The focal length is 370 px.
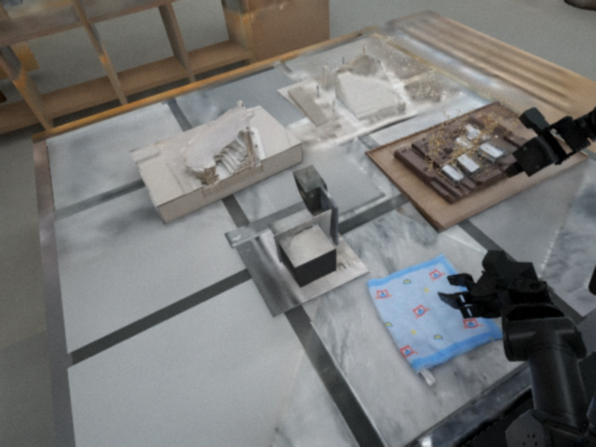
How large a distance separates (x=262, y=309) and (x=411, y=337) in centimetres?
39.4

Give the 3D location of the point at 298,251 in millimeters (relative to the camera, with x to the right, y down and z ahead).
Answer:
(1, 69, 892)

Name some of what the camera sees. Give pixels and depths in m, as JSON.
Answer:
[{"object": "white architectural model", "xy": [345, 100], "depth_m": 1.604}]

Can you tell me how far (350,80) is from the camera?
1.606 meters

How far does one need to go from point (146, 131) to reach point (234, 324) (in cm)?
104.9

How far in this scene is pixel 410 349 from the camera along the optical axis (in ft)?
2.924

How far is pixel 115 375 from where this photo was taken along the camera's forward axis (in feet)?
3.028

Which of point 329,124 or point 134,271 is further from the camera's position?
point 329,124

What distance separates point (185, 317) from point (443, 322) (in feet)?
2.245

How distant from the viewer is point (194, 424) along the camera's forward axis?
836 millimetres

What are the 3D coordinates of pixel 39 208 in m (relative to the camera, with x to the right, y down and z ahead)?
(-0.949, -0.056, 1.354)

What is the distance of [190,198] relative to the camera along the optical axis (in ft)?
4.033

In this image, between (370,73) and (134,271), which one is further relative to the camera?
(370,73)

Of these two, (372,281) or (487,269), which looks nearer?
(487,269)

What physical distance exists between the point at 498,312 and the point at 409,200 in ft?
1.589

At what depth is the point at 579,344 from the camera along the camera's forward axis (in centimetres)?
64.7

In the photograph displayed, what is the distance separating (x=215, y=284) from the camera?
1.076 metres

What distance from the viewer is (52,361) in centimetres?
96.1
